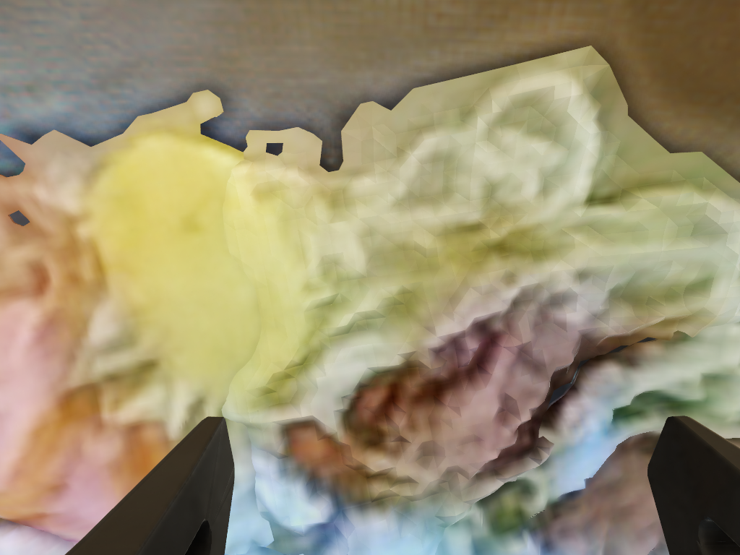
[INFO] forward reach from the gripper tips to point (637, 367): 1.3 inches.
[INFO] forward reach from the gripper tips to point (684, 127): 1.3 inches.
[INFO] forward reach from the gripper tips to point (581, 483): 0.7 inches.
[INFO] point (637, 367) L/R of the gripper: Right.
